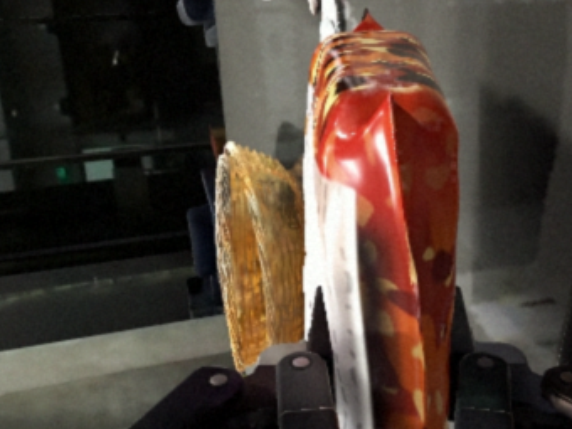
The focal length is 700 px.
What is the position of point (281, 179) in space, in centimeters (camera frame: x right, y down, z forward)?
(-0.3, -3.2, 65.1)

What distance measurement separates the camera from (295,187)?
66.8cm

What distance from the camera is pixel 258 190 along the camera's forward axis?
62.2 cm

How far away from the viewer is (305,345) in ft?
0.588

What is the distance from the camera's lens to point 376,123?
13.8 cm

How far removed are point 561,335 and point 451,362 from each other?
0.103m

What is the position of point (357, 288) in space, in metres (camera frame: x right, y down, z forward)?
(0.016, 0.017, 0.159)

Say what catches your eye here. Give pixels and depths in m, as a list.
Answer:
- tan wicker basket (290, 313): 0.635 m

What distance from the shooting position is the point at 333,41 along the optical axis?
239 millimetres

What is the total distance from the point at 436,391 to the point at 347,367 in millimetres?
22

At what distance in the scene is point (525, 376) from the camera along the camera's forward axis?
160 mm

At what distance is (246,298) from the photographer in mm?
609

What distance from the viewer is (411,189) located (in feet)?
0.463

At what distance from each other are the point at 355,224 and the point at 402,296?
19mm

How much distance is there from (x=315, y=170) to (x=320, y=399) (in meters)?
0.054
